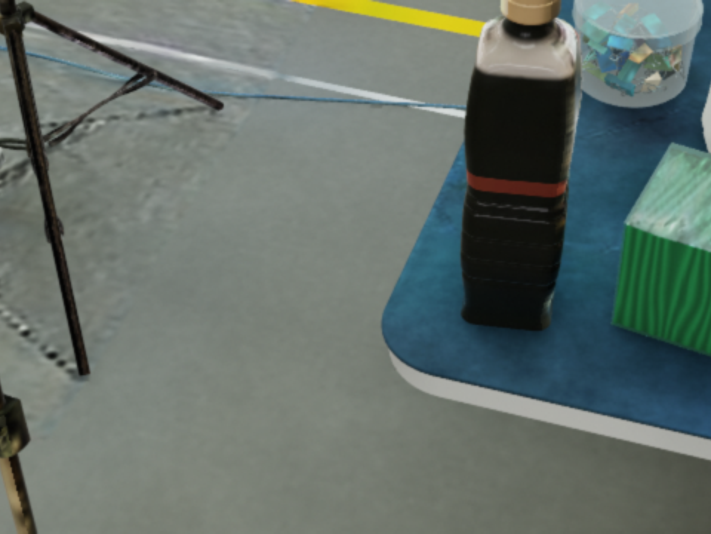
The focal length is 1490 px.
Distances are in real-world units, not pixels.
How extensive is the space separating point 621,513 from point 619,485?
4.3 cm

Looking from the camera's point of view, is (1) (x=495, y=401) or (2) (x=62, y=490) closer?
(1) (x=495, y=401)

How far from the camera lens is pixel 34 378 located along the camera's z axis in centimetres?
197.4

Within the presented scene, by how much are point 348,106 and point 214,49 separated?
11.03 inches

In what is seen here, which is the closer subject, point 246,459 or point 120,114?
point 246,459

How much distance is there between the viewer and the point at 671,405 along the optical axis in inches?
38.39

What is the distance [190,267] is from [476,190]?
1218 millimetres

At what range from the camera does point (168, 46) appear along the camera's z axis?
2521 millimetres

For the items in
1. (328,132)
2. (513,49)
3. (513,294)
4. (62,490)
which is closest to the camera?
(513,49)

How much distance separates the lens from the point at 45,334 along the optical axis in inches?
80.04

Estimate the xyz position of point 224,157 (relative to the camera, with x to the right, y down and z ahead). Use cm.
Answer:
(-20.3, -16.9, 230.3)

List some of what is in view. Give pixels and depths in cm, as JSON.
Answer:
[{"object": "dark bottle", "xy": [504, 181], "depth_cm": 93.7}, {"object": "clear plastic tub", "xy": [667, 73], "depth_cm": 118.3}]

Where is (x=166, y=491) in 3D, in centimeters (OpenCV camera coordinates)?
(-23.4, 27.8, 183.4)

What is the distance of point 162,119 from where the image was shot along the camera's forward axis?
7.795ft

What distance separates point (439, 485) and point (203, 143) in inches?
29.91

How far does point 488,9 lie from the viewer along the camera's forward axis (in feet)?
8.47

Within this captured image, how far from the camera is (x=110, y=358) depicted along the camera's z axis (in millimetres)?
1999

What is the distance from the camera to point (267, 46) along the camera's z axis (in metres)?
2.52
